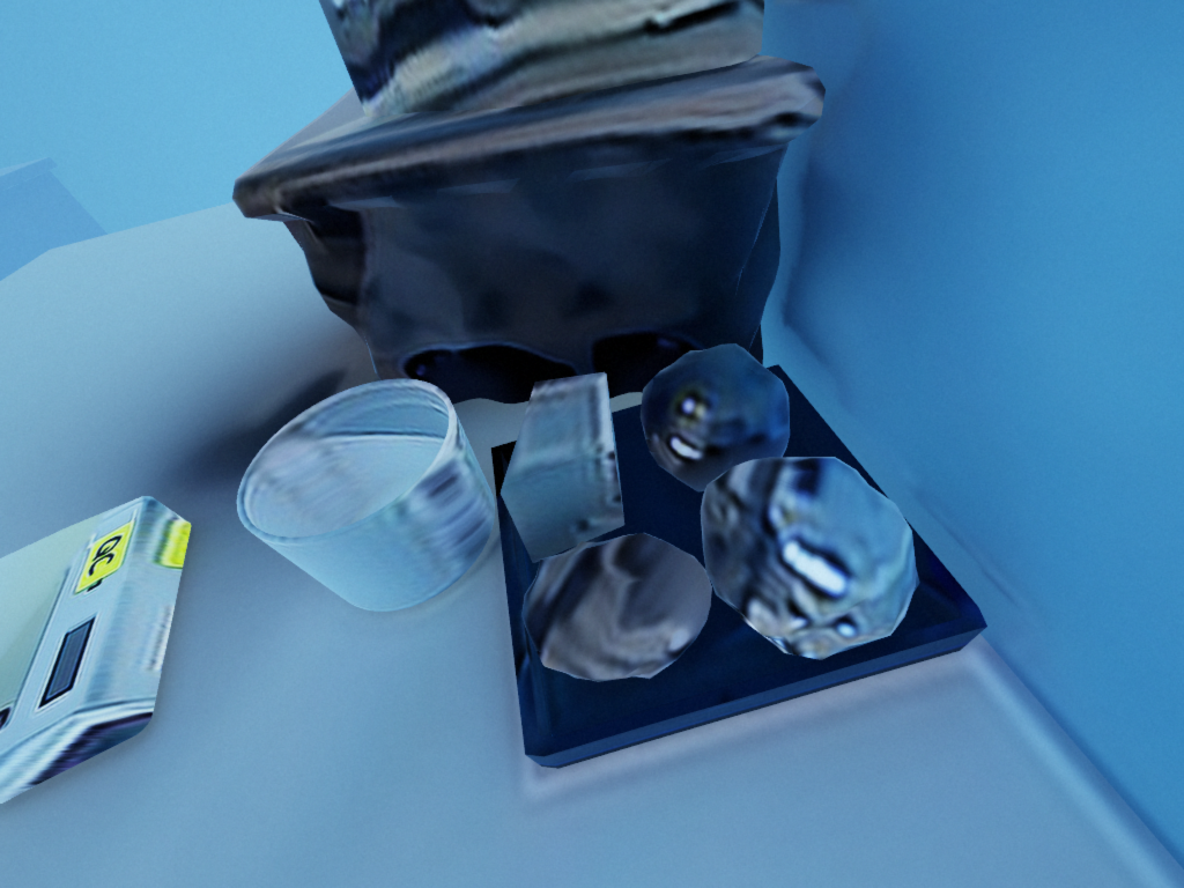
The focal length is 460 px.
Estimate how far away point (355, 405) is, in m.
0.17
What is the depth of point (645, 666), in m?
0.11
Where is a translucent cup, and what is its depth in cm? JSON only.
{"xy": [400, 460], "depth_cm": 18.6}
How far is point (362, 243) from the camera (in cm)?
16.2
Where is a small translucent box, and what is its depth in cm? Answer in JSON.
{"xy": [556, 439], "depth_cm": 13.0}
